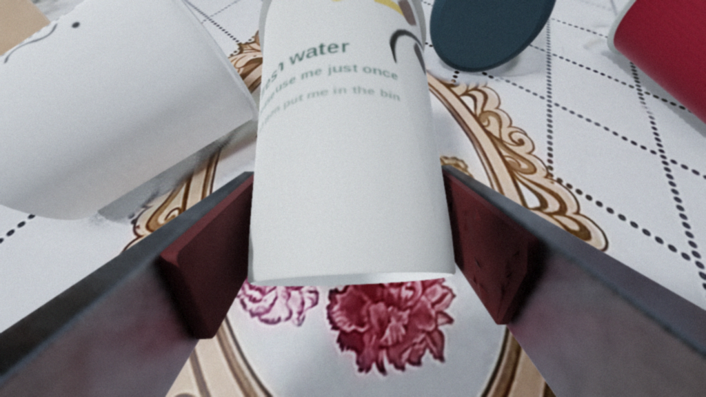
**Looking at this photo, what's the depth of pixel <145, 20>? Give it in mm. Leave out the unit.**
78

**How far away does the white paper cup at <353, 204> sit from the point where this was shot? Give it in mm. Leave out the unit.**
41

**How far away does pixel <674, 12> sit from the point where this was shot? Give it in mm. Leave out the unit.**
123

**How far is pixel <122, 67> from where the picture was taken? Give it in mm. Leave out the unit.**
78

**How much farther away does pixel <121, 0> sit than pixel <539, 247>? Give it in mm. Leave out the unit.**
40

